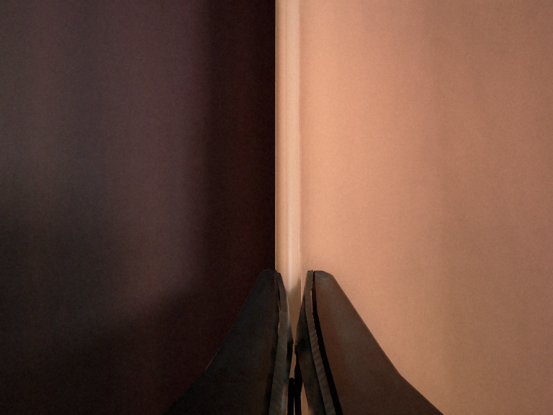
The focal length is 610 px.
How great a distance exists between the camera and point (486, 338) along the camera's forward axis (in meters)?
0.14

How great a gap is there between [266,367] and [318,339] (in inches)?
0.44

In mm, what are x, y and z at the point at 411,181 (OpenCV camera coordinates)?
(29, -6, 132)

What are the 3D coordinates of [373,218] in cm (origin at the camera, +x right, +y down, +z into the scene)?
(2.0, 0.2, 12.5)

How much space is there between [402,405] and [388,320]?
62mm

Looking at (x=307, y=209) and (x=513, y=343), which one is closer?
(x=307, y=209)

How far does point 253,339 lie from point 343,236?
0.05 meters

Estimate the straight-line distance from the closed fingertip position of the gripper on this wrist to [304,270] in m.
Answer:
0.01

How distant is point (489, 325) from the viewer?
136mm

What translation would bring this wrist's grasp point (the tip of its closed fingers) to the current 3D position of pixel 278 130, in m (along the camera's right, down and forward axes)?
(-0.002, -0.029, 0.000)

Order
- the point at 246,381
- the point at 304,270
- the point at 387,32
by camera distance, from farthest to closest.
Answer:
the point at 387,32 → the point at 304,270 → the point at 246,381

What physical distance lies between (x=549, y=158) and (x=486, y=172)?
2.5cm

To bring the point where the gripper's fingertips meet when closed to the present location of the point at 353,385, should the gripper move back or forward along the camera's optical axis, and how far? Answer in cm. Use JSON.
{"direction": "back", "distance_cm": 3.7}

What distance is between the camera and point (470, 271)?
0.14 meters

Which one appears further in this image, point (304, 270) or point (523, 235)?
point (523, 235)

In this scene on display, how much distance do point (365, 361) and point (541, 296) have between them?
92 millimetres

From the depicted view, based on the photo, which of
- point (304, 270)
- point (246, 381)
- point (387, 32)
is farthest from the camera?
point (387, 32)

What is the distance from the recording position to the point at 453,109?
0.466 ft

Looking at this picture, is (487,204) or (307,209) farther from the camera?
(487,204)

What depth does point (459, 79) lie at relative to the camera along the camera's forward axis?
0.474 feet

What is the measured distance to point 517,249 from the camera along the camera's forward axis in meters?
0.14

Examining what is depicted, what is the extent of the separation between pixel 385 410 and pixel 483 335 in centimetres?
8.3

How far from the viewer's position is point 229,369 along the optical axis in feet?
0.22

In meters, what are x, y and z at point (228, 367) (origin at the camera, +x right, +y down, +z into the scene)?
(-0.005, 0.018, 0.068)

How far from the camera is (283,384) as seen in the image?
2.58 inches

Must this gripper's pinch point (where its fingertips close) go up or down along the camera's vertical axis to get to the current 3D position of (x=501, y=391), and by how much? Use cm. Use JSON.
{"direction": "down", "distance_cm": 2.5}

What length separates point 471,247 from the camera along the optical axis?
138 millimetres
